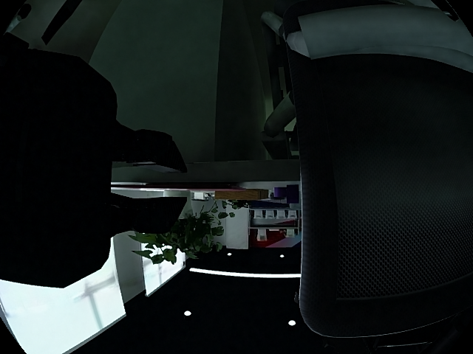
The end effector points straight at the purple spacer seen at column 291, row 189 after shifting 5 inches right and 0 inches down.
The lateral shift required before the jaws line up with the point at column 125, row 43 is 8 inches left.
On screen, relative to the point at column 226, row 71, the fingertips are lower.
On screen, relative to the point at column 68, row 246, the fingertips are higher.
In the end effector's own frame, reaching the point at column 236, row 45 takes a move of 2 inches right, 13 inches up and 6 inches forward.
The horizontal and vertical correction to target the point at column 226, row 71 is 2 inches right and 8 inches up.
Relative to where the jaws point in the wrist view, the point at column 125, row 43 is 13 inches up.
